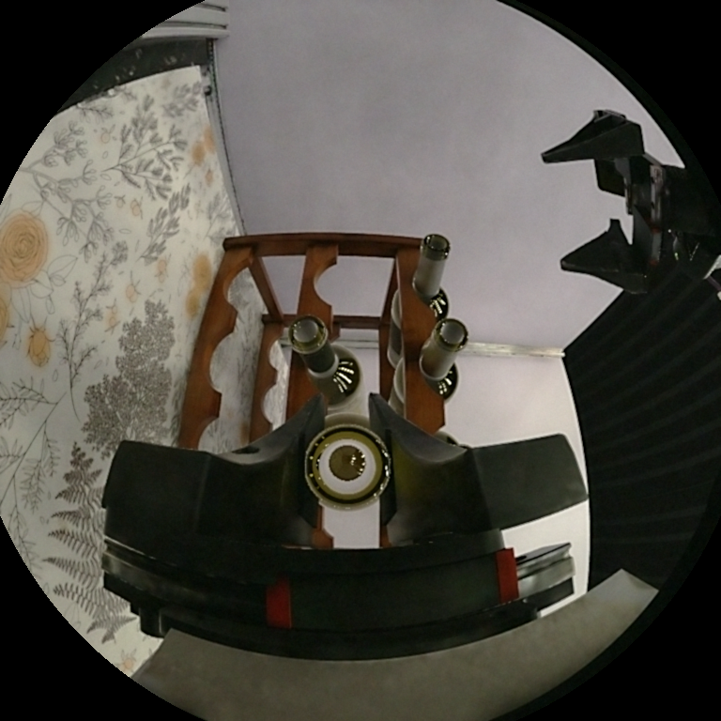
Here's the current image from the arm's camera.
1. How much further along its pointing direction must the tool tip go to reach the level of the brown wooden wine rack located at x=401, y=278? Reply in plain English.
The remaining forward travel before the fingers are even with the brown wooden wine rack located at x=401, y=278 is 18.0 centimeters.
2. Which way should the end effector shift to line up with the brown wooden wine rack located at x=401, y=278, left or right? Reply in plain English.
From the hand's current position, the brown wooden wine rack located at x=401, y=278 is to the right.
